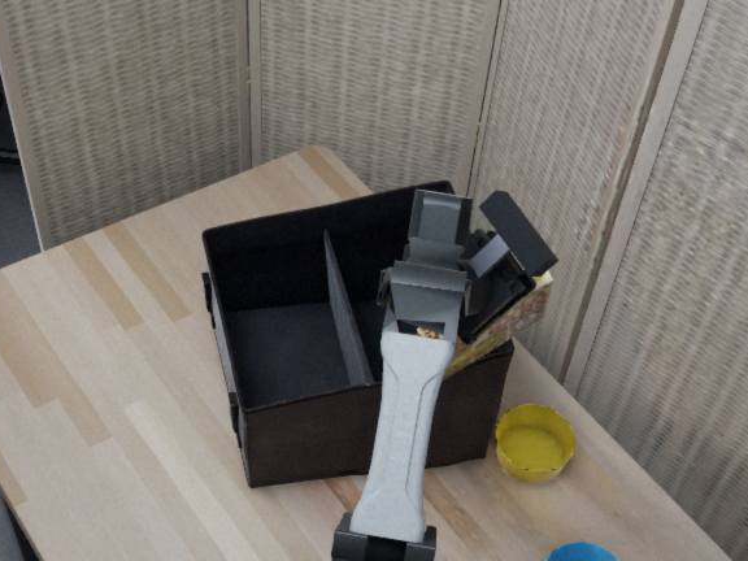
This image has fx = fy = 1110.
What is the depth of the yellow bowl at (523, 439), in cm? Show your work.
Physical size ~ 11.8 cm
Edges: (535, 404), (535, 482)
Size in the image = 482 - 404 = 78 px
Depth = focal length * physical size / size in the image = 1110 * 11.8 / 78 = 167.9 cm
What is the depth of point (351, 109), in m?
1.947
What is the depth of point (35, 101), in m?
1.690
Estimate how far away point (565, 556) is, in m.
1.488
